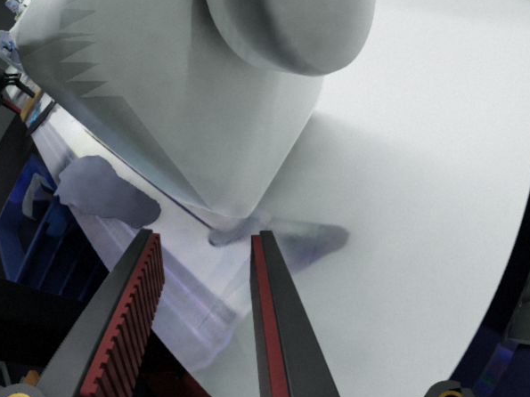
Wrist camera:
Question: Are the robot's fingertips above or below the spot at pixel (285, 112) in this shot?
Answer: Below

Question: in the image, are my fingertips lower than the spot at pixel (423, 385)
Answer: No

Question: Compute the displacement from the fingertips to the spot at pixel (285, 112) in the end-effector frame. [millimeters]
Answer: Right 46 millimetres, up 42 millimetres and forward 110 millimetres

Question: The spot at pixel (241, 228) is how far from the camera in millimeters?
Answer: 284 millimetres

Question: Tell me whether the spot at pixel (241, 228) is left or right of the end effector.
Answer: Right

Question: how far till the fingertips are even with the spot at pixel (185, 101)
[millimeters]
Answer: 20 millimetres

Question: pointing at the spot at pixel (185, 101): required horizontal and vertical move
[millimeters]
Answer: Left 8 millimetres and up 56 millimetres

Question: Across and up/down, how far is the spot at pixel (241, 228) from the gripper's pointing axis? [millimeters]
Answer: Right 20 millimetres and down 67 millimetres

